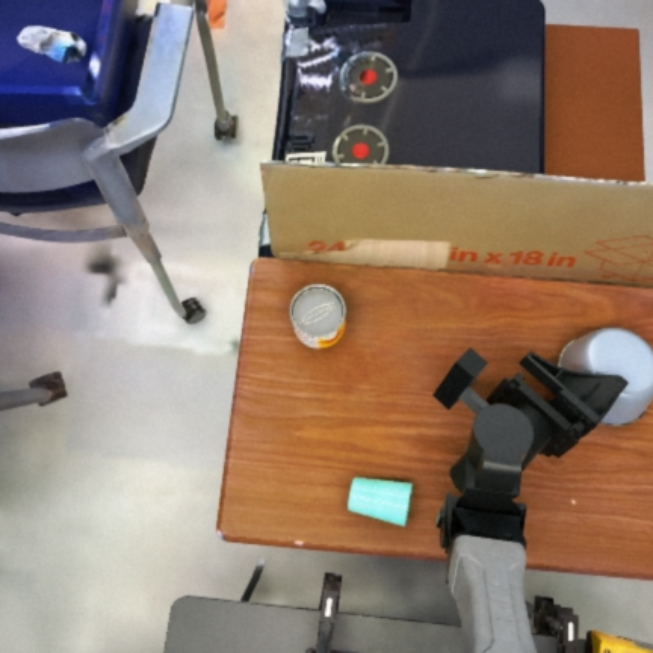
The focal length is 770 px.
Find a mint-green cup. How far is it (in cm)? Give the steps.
Location: (390, 493)
Edge pixels: (349, 494), (409, 505)
Span in pixels = √((409 − 349)² + (505 − 494)²) = 61 px
True span ≈ 6.8 cm
Distance = focal length × true span ÷ span in pixels = 770 × 6.8 ÷ 61 = 85.8 cm
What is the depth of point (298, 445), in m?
0.92
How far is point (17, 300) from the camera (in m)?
1.77
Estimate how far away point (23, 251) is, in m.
1.80
